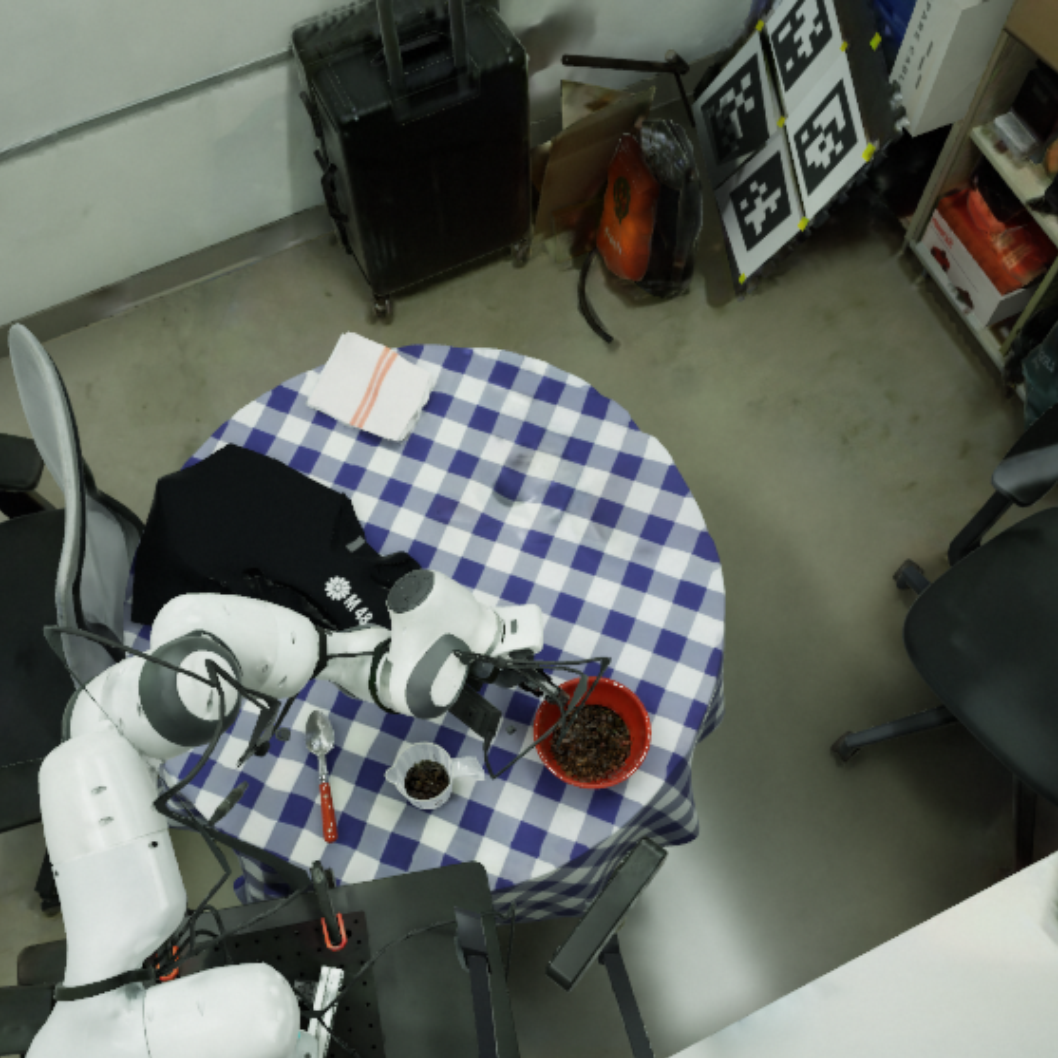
1. Check whether the white towel seen at column 346, row 386 measures more than 7 centimeters from side to side.
(1) Yes (2) No
(1)
2. hey which is further back, the clear measuring cup seen at column 411, row 753 or the desk chair seen at column 1026, row 612
(1) the desk chair (2) the clear measuring cup
(1)
3. Between the black suitcase seen at column 447, row 78 and the white towel seen at column 346, row 386, which is further from where the shot was taken?
(1) the white towel (2) the black suitcase
(2)
4. Which one is closer up, the red bowl seen at column 604, row 688 or the bag seen at column 641, row 168?
(1) the bag (2) the red bowl
(2)
